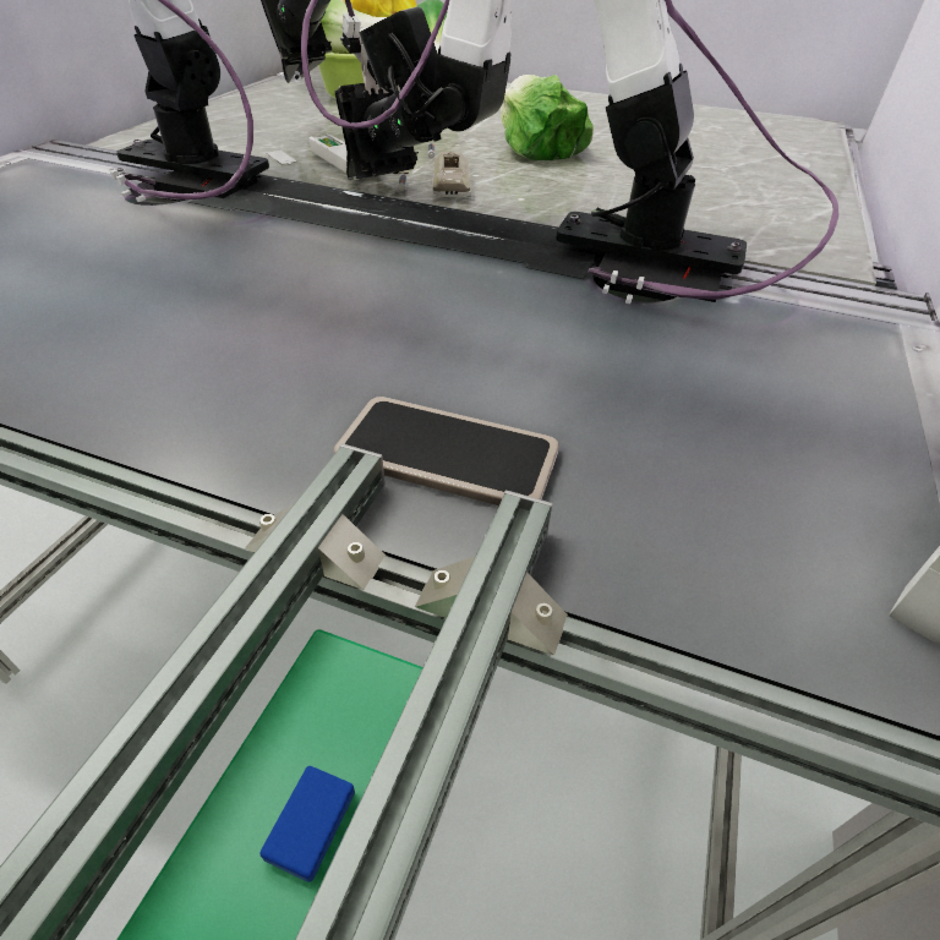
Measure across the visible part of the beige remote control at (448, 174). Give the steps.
Actual span ≈ 5.0 cm
Edges: (433, 174), (469, 174)
Span in pixels = 469 - 433 = 36 px
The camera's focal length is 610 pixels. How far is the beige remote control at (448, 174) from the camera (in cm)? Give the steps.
Depth = focal length * actual span / span in pixels = 610 * 5.0 / 36 = 84.7 cm
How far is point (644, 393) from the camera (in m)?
0.504
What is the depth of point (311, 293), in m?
0.610
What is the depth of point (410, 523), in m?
0.393
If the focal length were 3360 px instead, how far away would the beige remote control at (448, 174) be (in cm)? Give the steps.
Depth = focal length * actual span / span in pixels = 3360 * 5.0 / 36 = 466.7 cm
